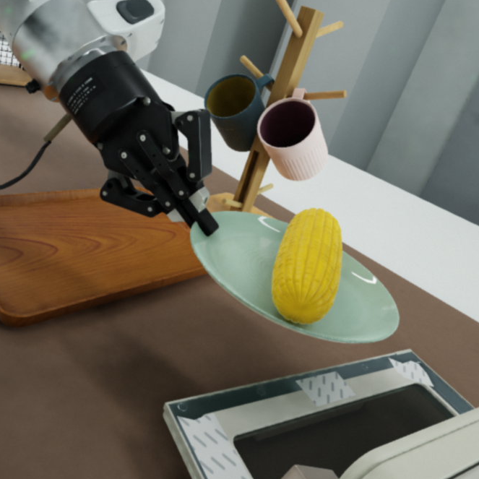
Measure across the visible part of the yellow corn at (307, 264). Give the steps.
Physical size ≈ 4.8 cm
Endpoints: (276, 258), (340, 272)
Size in the image = √((340 - 276)² + (272 - 258)²) = 66 px
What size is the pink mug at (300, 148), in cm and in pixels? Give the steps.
Physical size ≈ 11.9 cm
Endpoints: (276, 101), (314, 176)
Size in the image = √((314 - 276)² + (176 - 101)²) = 84 px
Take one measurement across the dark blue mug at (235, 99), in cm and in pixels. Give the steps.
Physical size ≈ 9.9 cm
Endpoints: (222, 137), (244, 74)
Size in the image = √((244 - 222)² + (137 - 74)²) = 67 px
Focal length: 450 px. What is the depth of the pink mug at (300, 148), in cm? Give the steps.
Depth = focal length × physical size / size in the image = 450 × 11.9 / 84 = 63.8 cm
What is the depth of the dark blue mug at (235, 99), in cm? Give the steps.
Depth = focal length × physical size / size in the image = 450 × 9.9 / 67 = 66.5 cm
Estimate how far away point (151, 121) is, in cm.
38.0
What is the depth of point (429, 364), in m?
0.526
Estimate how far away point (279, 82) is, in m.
0.635
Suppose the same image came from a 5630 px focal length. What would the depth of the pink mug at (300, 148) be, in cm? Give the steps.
Depth = focal length × physical size / size in the image = 5630 × 11.9 / 84 = 797.6 cm
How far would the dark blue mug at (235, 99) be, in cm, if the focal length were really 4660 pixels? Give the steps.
Depth = focal length × physical size / size in the image = 4660 × 9.9 / 67 = 688.6 cm
